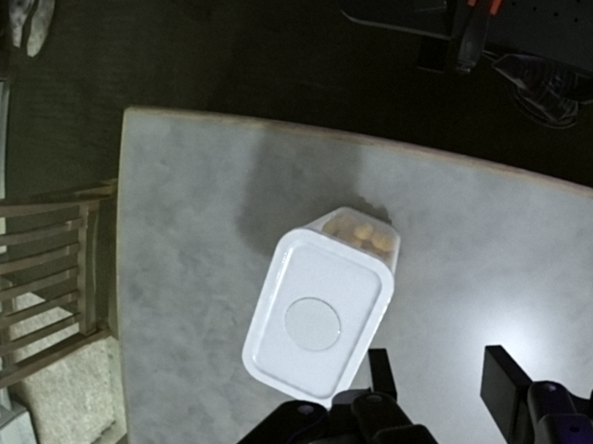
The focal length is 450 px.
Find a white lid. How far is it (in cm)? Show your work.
Position in the image: (355, 286)
Edge pixels: (260, 293), (370, 341)
Span in the image = √((370 - 260)² + (341 - 293)²) = 120 px
Actual span ≈ 10.5 cm
Depth = focal length · actual span / span in the image = 450 · 10.5 / 120 = 39.4 cm
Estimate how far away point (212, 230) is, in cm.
56.9
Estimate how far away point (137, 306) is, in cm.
63.3
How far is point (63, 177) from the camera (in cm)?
150.6
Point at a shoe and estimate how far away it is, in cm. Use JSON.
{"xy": [40, 31], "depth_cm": 131.1}
